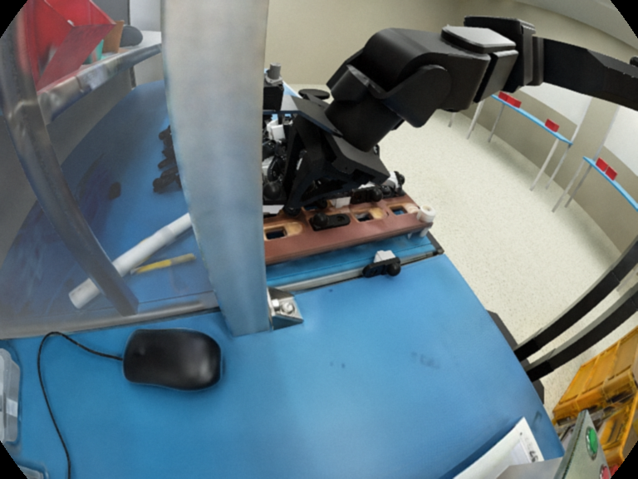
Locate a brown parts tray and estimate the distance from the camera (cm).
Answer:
[301,244], 30.1 cm

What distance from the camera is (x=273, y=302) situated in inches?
10.14

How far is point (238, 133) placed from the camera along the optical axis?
109 millimetres

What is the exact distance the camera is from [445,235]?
5.957 feet

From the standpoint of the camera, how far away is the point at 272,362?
0.784ft

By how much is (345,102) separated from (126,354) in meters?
0.312

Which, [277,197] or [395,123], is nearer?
[395,123]

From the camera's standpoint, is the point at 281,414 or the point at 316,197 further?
the point at 316,197

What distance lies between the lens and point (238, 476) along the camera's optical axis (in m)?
0.154

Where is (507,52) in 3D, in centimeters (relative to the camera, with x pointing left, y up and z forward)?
(-20.4, 20.1, 17.5)

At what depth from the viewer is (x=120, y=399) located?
175 millimetres

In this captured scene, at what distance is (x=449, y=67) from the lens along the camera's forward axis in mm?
154

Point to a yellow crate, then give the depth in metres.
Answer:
(557, 412), 0.816 metres

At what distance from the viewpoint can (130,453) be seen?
0.140m

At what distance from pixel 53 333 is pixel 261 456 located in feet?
0.955

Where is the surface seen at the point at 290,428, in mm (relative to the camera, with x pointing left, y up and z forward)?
(26, -174, 194)

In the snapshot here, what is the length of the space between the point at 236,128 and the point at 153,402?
0.258m

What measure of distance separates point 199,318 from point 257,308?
9.1 cm

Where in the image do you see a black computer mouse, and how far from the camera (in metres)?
(169, 348), 0.200 metres

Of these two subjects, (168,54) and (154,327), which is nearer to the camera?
(168,54)
